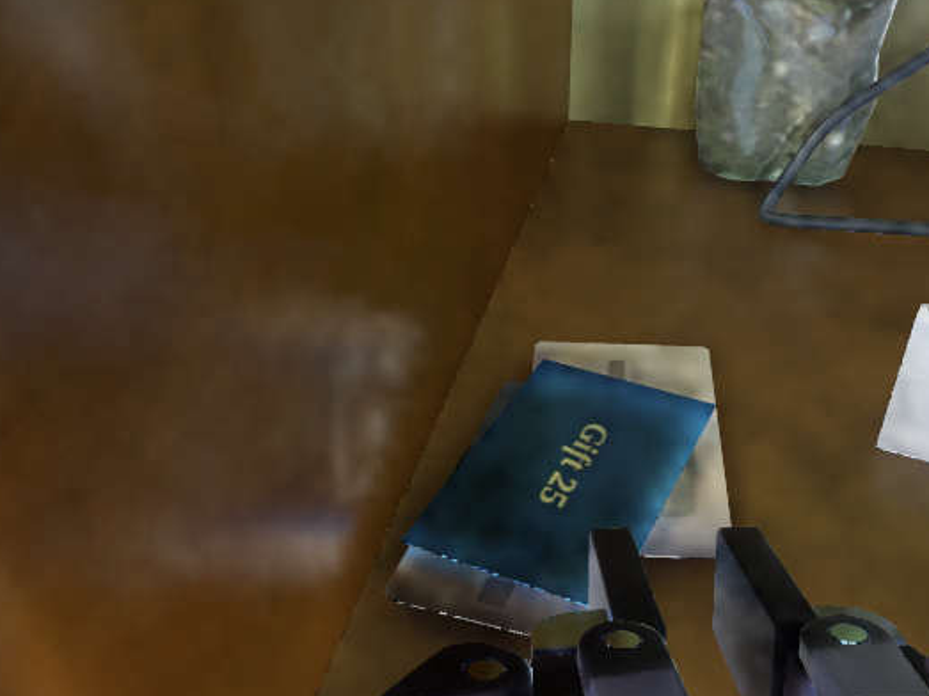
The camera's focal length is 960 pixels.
In the end effector's frame, what displacement reaches the card at pixel (459, 597), in m? Answer in a sentence. Go 0.041 meters left, 0.025 meters down and 0.042 meters forward.
How far left or right of the fingertips is the cards at pixel (523, 485), in m? Tell me briefly. 0.025 meters left.
Along the approach axis only, how far from the fingertips to the cards at pixel (523, 485), in m? Answer in a sentence. That'd be 0.073 meters.
